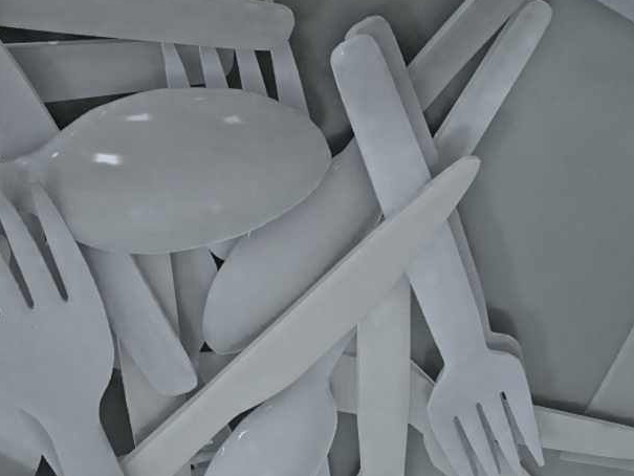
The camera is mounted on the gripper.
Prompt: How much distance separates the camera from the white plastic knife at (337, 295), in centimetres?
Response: 24.1 cm or so.

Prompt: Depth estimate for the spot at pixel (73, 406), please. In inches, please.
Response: Approximately 9.1 in.

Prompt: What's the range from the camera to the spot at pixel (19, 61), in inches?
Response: The spot at pixel (19, 61) sits about 7.8 in away.

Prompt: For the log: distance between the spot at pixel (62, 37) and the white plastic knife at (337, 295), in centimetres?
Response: I'd say 7.6 cm.

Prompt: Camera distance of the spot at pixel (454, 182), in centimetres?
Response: Roughly 23.3 cm.

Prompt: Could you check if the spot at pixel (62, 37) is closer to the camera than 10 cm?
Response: Nope

